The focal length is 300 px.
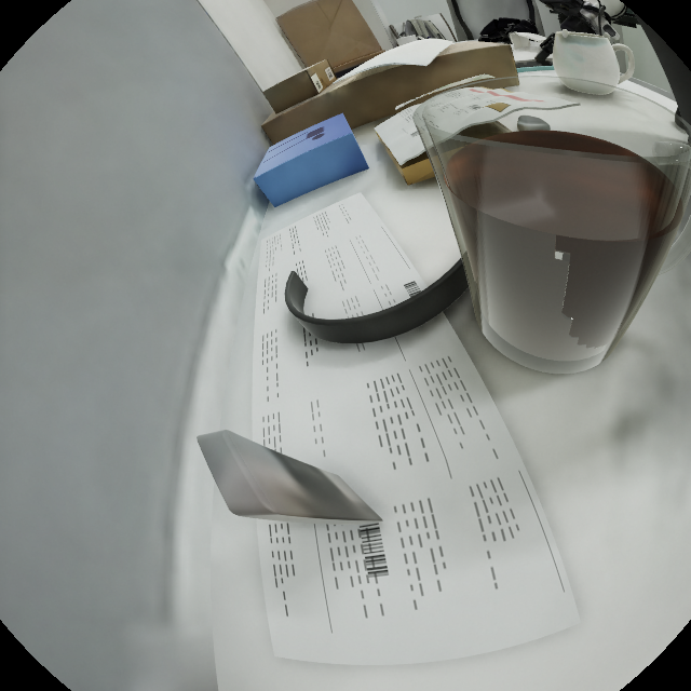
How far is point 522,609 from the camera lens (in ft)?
0.244

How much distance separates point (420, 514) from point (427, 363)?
0.249 ft

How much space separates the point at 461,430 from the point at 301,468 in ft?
0.241

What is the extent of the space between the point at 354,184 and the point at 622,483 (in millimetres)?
338

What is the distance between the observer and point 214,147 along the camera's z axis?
0.270m

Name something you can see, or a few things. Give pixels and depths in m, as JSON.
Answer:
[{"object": "white paper", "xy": [396, 56], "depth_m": 0.301}, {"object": "blue box", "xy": [312, 152], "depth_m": 0.291}, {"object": "black band", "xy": [401, 324], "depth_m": 0.163}, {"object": "small brown box", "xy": [297, 83], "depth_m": 0.366}]

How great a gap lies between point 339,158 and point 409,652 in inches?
15.97

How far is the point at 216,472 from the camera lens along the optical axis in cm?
7.3

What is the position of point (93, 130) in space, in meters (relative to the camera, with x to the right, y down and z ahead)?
(-0.178, -0.152, 0.122)

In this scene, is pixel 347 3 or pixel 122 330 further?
pixel 347 3

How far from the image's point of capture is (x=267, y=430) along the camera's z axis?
6.89 inches

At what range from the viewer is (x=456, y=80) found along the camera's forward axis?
13.21 inches

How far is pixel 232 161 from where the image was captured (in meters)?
0.303

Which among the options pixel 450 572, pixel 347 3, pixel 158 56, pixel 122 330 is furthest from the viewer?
pixel 347 3

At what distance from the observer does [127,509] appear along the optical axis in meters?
0.111

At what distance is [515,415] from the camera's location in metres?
0.123

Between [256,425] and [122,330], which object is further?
[256,425]

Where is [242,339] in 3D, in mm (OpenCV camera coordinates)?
(-83, -5, 235)
